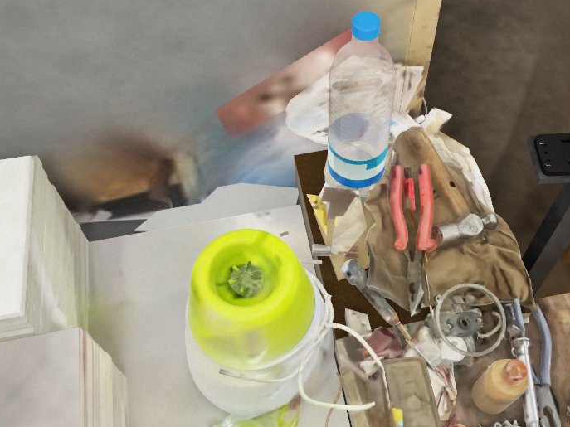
Operator: gripper aperture needed for the clear water bottle seen at (372,66), in centimeters?
Robot: roughly 7.8 cm
Operator: Distance of the clear water bottle seen at (372,66) from the lens, in centimeters?
Robot: roughly 72.5 cm
